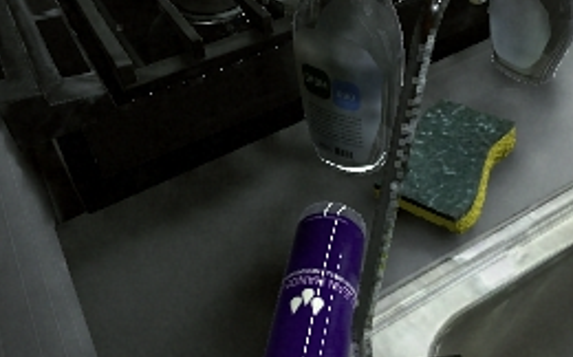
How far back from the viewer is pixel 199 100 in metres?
0.482

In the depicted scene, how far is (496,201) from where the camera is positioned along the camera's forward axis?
1.498ft

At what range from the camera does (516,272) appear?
1.345 feet

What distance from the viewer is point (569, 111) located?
51.6 centimetres

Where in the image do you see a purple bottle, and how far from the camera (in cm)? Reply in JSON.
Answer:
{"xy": [333, 234], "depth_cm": 39.2}

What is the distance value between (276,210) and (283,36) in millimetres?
138

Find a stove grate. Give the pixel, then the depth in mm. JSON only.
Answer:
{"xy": [199, 56], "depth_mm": 468}

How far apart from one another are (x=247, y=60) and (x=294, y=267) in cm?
18.0

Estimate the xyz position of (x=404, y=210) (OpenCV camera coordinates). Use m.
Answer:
(0.089, 0.023, 0.462)

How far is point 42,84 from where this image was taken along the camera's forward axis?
1.460 feet

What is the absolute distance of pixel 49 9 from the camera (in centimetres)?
53.4

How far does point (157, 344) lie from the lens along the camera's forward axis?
41.0 cm

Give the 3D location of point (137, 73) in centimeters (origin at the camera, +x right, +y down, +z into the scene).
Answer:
(-11.0, -7.9, 46.5)

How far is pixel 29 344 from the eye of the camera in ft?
0.768

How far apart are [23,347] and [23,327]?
0.015m

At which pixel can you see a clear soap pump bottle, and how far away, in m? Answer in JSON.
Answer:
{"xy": [521, 3], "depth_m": 0.501}

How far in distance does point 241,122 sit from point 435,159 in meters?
0.163
